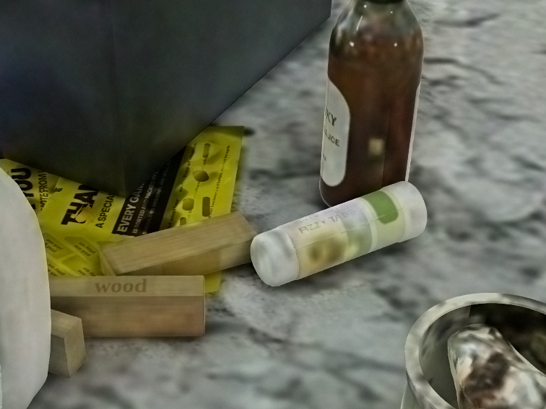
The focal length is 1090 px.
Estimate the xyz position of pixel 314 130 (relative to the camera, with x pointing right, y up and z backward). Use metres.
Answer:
(0.025, 0.045, -0.663)

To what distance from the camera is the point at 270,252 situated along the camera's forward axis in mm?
523

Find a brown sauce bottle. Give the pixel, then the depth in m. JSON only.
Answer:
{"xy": [383, 71], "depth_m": 0.533}

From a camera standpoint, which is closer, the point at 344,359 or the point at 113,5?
the point at 344,359

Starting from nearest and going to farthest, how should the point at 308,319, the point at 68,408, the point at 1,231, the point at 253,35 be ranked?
the point at 1,231 < the point at 68,408 < the point at 308,319 < the point at 253,35

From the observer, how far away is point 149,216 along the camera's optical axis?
58.2 centimetres

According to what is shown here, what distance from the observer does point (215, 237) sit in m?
0.543

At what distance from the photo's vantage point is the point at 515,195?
0.611 m

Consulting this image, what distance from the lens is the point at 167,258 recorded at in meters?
0.528

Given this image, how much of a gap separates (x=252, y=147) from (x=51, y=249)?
0.148m

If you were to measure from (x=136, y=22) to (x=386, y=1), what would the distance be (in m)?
0.126

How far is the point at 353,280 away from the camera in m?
0.545

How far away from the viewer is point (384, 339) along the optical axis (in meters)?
0.510

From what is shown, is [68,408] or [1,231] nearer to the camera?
[1,231]

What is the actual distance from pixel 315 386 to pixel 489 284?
11.7cm

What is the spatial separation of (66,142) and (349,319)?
18.6 cm

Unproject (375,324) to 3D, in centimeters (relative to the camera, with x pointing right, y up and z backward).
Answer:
(4.9, -5.8, -51.8)

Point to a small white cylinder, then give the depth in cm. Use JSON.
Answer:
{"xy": [321, 244], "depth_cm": 53.1}

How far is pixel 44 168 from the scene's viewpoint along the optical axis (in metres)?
0.612
